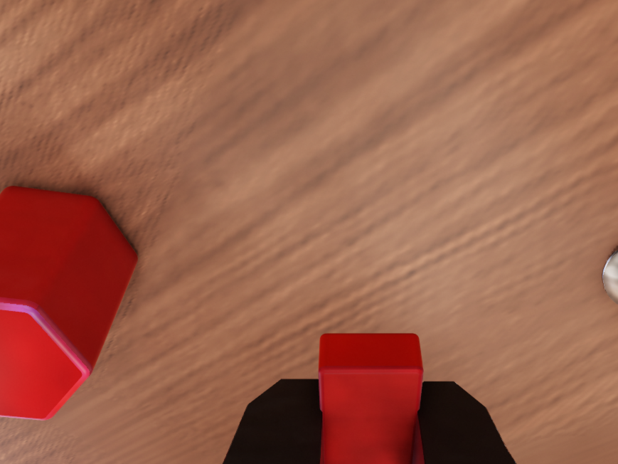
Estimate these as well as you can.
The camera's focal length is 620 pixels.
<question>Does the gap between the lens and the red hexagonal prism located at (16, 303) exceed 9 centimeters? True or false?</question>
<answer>True</answer>
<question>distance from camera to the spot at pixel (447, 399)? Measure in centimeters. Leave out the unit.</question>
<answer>10.4</answer>
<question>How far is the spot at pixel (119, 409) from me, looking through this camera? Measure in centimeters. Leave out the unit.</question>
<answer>20.7</answer>
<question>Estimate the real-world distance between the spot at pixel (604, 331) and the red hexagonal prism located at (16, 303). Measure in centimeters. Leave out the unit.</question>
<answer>15.7</answer>
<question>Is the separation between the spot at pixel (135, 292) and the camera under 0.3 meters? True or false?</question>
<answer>True</answer>
